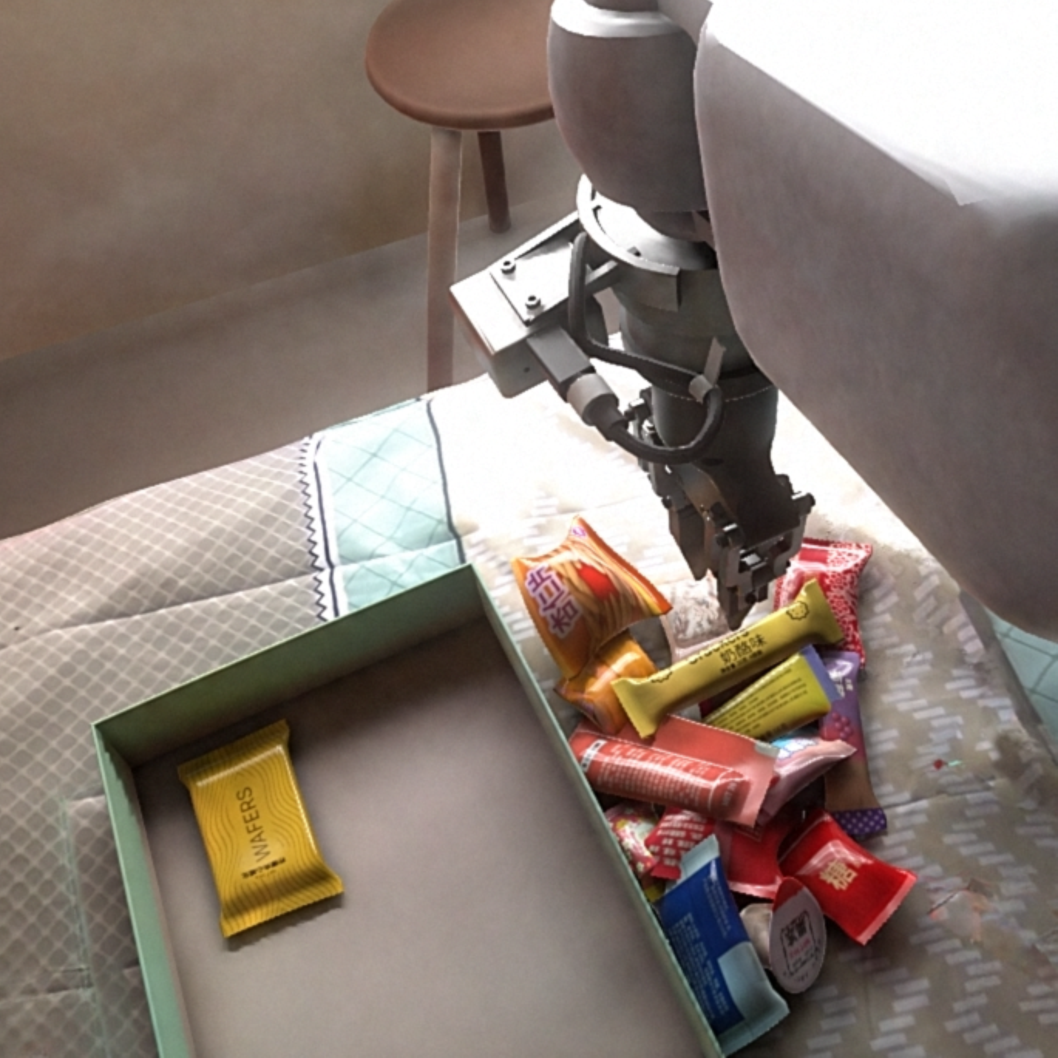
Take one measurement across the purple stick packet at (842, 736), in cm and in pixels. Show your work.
Real span: about 9.7 cm
Endpoints: (829, 650), (858, 832)
Span in pixels = sqrt((858 - 829)^2 + (832 - 650)^2) = 184 px
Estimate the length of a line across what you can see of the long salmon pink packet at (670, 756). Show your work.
Real span: about 4.6 cm
Endpoints: (659, 804), (680, 718)
Span in pixels = sqrt((680 - 659)^2 + (804 - 718)^2) = 89 px
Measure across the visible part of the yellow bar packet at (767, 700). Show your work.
Real span: about 3.0 cm
Endpoints: (754, 682), (790, 731)
Span in pixels = sqrt((790 - 754)^2 + (731 - 682)^2) = 61 px
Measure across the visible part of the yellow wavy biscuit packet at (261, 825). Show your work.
Real span: about 5.6 cm
Endpoints: (204, 845), (307, 810)
Span in pixels = sqrt((307 - 204)^2 + (845 - 810)^2) = 109 px
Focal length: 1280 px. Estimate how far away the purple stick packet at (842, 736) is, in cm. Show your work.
Distance from the camera = focal length * real span / span in pixels = 1280 * 9.7 / 184 = 67.5 cm
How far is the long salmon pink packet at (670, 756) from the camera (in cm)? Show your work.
Distance from the camera = focal length * real span / span in pixels = 1280 * 4.6 / 89 = 66.2 cm
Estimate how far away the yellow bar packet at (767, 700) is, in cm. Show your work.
Distance from the camera = focal length * real span / span in pixels = 1280 * 3.0 / 61 = 63.0 cm
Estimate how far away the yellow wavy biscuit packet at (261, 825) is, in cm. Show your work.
Distance from the camera = focal length * real span / span in pixels = 1280 * 5.6 / 109 = 65.8 cm
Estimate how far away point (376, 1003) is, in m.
0.606
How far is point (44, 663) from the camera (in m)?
0.764
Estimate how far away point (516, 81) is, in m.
1.200
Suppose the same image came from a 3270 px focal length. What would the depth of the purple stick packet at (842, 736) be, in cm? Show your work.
Distance from the camera = focal length * real span / span in pixels = 3270 * 9.7 / 184 = 172.4 cm
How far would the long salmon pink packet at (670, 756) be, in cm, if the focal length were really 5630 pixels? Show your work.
Distance from the camera = focal length * real span / span in pixels = 5630 * 4.6 / 89 = 291.0 cm
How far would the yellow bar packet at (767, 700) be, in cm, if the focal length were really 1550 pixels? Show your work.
Distance from the camera = focal length * real span / span in pixels = 1550 * 3.0 / 61 = 76.2 cm
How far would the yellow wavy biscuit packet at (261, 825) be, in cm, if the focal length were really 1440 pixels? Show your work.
Distance from the camera = focal length * real span / span in pixels = 1440 * 5.6 / 109 = 74.0 cm
